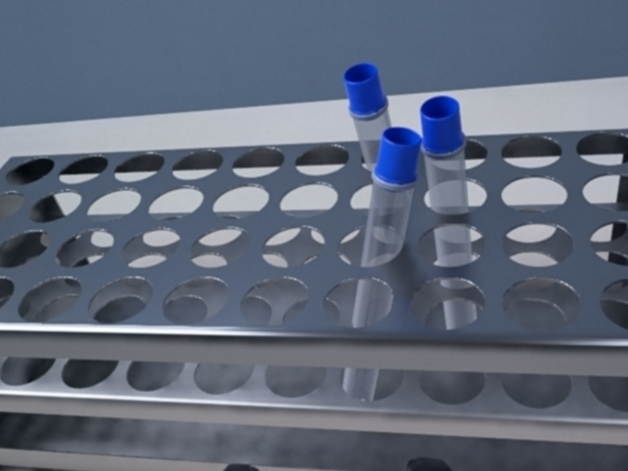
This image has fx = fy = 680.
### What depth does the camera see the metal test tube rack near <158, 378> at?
The camera is 30.3 cm from the metal test tube rack near <158, 378>.

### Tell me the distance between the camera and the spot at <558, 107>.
Roughly 43.2 cm from the viewpoint.

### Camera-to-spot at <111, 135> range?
Looks like 51.1 cm.

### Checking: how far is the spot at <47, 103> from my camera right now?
Its depth is about 91.7 cm.

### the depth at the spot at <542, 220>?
21.4 cm or so.

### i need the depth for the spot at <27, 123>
Somewhere near 94.5 cm.

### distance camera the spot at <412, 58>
Maybe 77.7 cm.

